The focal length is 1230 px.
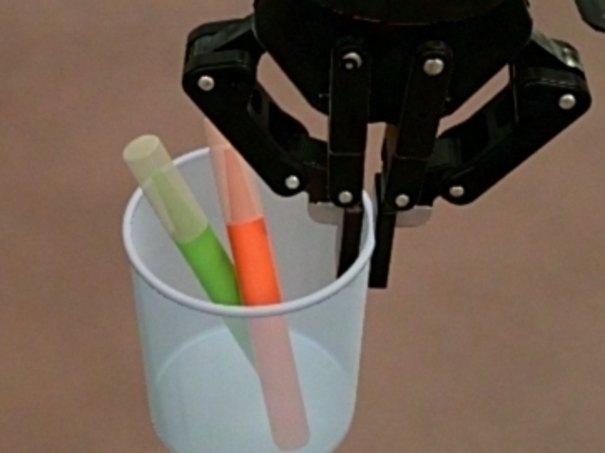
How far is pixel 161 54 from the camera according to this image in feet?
2.80

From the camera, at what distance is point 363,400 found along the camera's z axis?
2.093 ft

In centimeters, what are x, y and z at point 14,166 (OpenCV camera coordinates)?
(-18.1, -3.8, 75.9)

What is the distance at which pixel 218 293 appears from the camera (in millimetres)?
461

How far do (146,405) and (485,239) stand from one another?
0.755ft

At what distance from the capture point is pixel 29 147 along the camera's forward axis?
77.3cm

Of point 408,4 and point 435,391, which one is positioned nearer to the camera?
point 408,4

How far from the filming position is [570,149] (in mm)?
797

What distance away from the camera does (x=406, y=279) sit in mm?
703

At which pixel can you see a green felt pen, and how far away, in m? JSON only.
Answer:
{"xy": [219, 288], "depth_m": 0.459}

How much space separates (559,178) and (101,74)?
12.27 inches

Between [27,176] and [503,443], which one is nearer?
[503,443]

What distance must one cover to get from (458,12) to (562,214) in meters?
0.43

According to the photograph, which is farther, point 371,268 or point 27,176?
point 27,176

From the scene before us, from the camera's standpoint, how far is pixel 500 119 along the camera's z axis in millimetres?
406

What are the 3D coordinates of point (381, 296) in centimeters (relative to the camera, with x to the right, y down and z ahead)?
(4.4, 3.9, 69.3)

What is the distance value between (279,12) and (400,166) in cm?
6.9

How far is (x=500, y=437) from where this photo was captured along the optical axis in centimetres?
62.6
